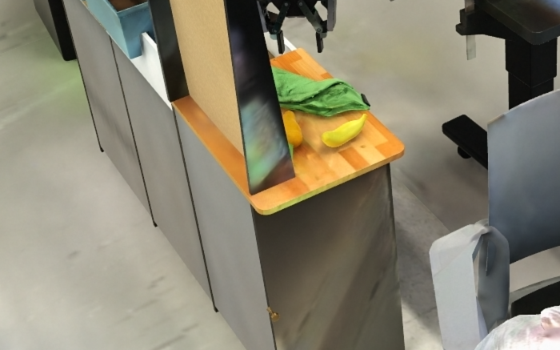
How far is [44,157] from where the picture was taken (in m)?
3.373

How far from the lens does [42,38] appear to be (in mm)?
3814

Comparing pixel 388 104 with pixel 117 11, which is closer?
pixel 117 11

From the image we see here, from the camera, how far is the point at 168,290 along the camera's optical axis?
115.80 inches

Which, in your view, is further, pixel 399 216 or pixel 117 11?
pixel 399 216

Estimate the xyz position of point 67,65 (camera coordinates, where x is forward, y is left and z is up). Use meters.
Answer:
(3.689, 0.595, 0.307)

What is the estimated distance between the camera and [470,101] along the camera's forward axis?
10.971ft

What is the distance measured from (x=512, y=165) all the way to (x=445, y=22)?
1.679 meters

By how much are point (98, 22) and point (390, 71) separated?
3.102 ft

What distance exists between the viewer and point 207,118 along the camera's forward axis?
2.454 meters

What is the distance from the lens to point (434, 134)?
325.6 centimetres

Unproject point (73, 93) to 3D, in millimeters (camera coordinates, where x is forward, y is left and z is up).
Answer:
(3579, 562, 222)

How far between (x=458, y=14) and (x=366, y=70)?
34.7 cm

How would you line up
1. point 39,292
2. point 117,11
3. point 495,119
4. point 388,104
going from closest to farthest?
point 495,119, point 117,11, point 39,292, point 388,104

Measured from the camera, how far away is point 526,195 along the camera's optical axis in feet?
6.638

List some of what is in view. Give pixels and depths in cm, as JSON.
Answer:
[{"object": "green towel", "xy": [297, 98], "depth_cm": 242.9}, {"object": "yellow banana", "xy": [333, 140], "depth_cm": 231.2}]

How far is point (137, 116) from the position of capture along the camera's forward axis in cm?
283.6

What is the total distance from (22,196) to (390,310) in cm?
109.9
